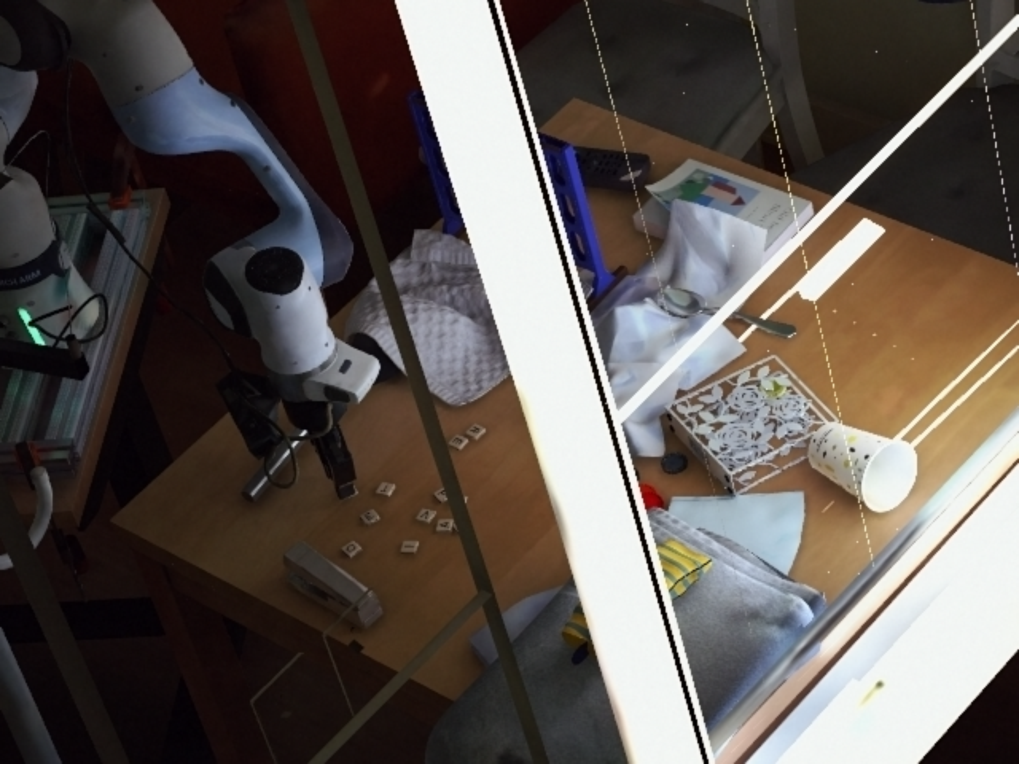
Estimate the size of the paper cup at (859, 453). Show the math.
Physical size ≈ 12.5 cm
Endpoints: (822, 426), (909, 490)
Size in pixels = √((909 − 822)² + (490 − 426)²) = 108 px
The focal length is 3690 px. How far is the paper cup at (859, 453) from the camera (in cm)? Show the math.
Distance = focal length × physical size / size in pixels = 3690 × 12.5 / 108 = 427.1 cm
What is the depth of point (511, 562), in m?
4.334
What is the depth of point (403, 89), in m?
5.583
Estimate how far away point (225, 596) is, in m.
4.444
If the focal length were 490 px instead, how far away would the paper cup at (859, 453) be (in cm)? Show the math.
Distance = focal length × physical size / size in pixels = 490 × 12.5 / 108 = 56.7 cm
